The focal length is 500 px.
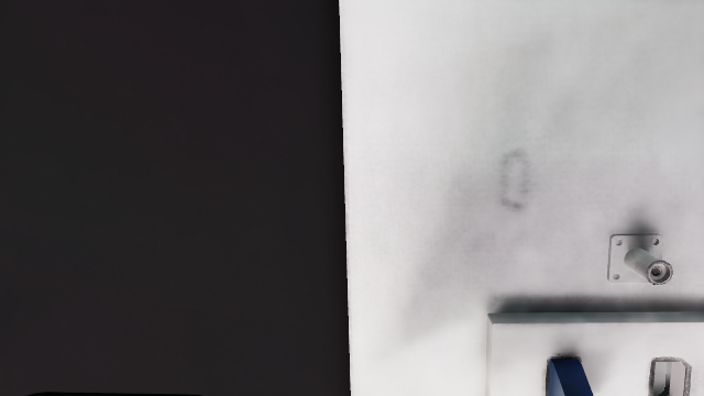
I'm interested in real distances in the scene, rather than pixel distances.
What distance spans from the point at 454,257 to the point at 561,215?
4.0 cm

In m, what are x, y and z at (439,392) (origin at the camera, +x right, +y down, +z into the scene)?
(0.033, 0.073, 0.189)

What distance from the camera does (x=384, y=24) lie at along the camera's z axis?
16.7 centimetres

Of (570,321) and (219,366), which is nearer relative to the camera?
(570,321)

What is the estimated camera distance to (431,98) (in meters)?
0.170

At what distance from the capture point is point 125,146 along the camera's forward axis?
7.29 inches

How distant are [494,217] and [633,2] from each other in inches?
3.24

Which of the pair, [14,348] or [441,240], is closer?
[441,240]

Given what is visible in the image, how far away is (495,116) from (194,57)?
0.353 ft

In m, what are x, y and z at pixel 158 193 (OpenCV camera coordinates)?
(-0.072, -0.002, 0.188)

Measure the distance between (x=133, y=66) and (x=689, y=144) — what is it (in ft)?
0.639

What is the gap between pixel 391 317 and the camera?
0.185 m

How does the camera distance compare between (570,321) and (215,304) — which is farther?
(215,304)

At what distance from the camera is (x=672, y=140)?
16.9 cm

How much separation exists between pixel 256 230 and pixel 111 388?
91 mm

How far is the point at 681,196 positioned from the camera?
0.172 m

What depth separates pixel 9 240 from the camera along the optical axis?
0.194 m

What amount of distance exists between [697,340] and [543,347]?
0.170ft

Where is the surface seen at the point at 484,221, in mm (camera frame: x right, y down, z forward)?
(47, 8, 177)

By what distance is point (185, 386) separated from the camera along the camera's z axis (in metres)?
0.201

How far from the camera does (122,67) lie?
0.591 ft
